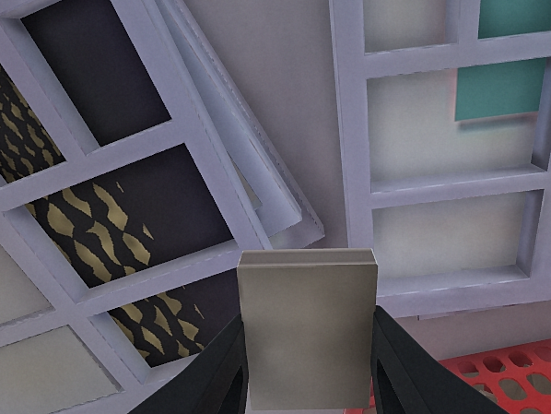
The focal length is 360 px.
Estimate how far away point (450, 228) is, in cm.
21.0
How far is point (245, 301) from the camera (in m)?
0.099
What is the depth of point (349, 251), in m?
0.102
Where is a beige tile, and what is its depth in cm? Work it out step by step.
Pixel: (322, 348)
Edge pixels: (244, 330), (372, 328)
Apparent span = sqrt((372 - 244)^2 + (330 - 328)^2) = 128 px
Physical span ≈ 3.7 cm
Distance = focal length * physical span / apparent span = 360 * 3.7 / 128 = 10.4 cm
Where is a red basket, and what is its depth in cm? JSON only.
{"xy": [546, 357], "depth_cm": 27.2}
